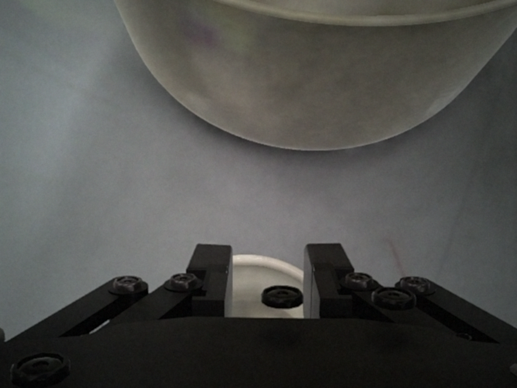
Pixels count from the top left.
Q: How much should the claw move across and up or down to aim at pixel [238, 64] (metres)? Number only. Count left and down as positive.
A: (0.008, -0.048)
Q: How much should the claw move across and up or down to aim at pixel [413, 75] (metres)? Number only. Count left and down as positive.
A: (-0.048, -0.044)
Q: How much should the claw move across and up or down to aim at pixel [137, 13] (metres)? Number only. Positive means left and down.
A: (0.043, -0.064)
Q: Along the approach direction, how far must the gripper still advance to reach pixel [413, 75] (metres)? Number only.
A: 0.064
